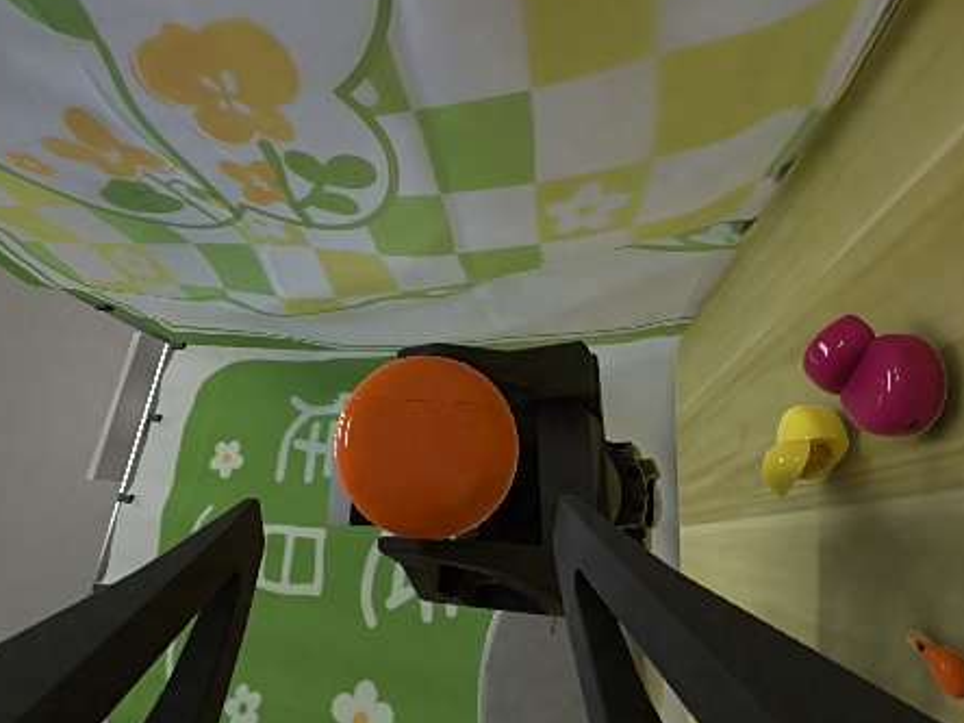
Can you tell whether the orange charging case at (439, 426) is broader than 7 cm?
No.
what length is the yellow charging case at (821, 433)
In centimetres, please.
5.4
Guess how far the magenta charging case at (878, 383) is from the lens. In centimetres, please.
22.0
